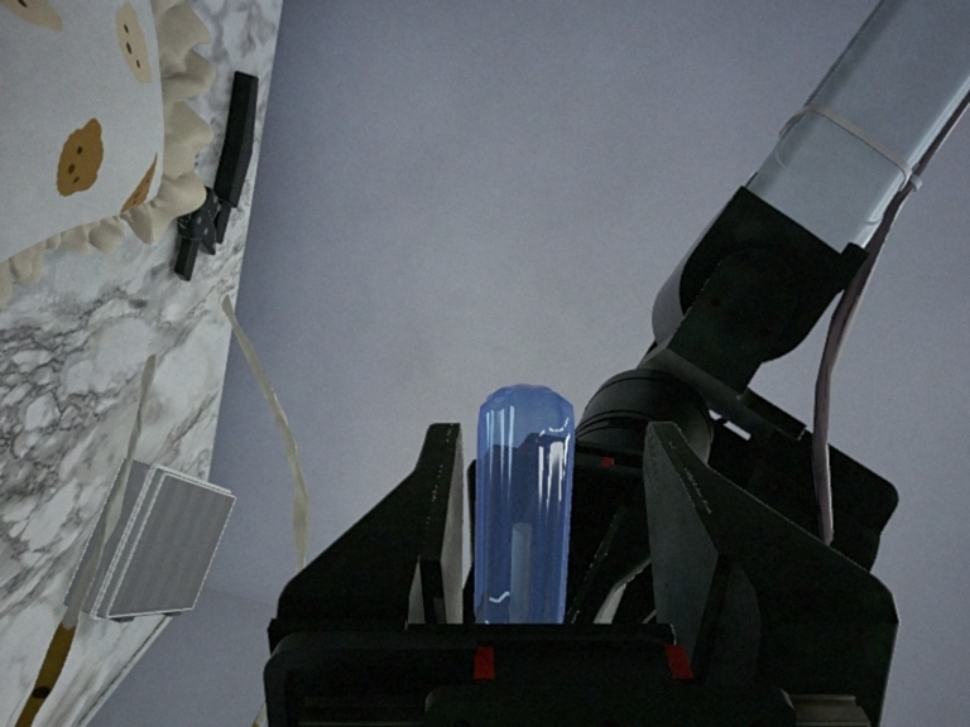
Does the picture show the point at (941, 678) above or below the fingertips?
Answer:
In the picture, the point at (941, 678) is below the fingertips.
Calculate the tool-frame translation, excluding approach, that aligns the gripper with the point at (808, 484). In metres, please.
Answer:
Go 0.12 m right and 0.07 m down.
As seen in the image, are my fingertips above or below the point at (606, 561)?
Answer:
The fingertips appear above the point at (606, 561) in the image.
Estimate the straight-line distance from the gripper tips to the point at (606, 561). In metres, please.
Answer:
Estimated at 0.03 m.
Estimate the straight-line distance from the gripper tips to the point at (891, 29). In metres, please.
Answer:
Estimated at 0.28 m.
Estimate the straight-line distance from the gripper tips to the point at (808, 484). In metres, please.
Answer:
Estimated at 0.19 m.
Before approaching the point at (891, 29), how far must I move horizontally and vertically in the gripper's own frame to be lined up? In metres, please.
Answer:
Move 0.16 m right and 0.11 m up.
